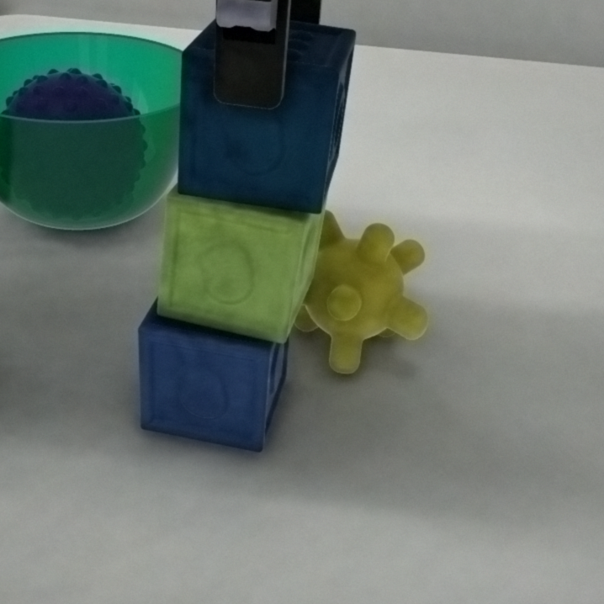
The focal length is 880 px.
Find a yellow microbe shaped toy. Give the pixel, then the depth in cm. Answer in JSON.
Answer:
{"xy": [357, 278], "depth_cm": 39.8}

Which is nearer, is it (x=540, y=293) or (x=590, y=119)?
(x=540, y=293)

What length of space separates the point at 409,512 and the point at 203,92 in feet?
0.59

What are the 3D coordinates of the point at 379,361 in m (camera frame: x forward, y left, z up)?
(0.430, -0.038, -0.029)

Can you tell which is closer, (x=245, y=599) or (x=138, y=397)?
(x=245, y=599)

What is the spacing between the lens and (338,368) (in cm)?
41.2

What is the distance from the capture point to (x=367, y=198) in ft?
1.90

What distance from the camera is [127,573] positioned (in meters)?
0.31

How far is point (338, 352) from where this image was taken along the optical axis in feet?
1.35

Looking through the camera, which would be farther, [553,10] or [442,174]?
[553,10]

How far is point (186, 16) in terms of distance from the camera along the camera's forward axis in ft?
2.82

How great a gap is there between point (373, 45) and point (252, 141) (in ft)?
1.96

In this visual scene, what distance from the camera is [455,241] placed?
53.8cm

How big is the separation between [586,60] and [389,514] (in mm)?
646

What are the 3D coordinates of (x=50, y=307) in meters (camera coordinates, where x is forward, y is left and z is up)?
(0.444, 0.129, -0.003)

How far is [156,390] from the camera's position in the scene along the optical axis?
1.184ft

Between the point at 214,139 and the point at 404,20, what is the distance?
0.59m

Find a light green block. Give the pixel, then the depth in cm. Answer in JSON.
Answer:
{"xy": [231, 268], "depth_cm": 32.9}

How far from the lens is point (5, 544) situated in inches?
12.49
